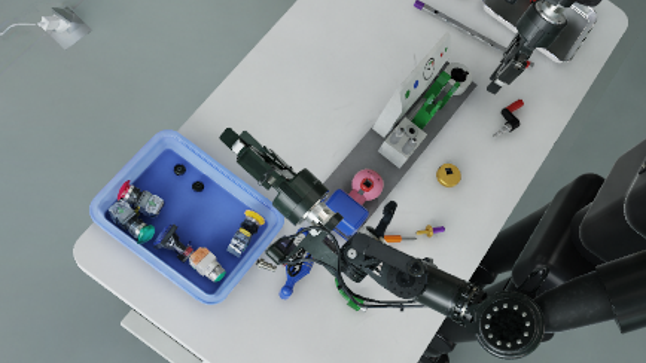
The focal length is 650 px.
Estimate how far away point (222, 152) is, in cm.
119.9
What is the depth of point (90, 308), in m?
1.806
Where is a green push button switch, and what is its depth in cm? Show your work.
Location: (130, 220)
Edges: (113, 203), (149, 239)
Size in the image = √((149 - 113)² + (239 - 203)²) = 51 px
True size ≈ 8.5 cm
Depth = focal length · true size / size in the image = 650 · 8.5 / 51 = 108.3 cm
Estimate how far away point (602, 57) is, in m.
1.432
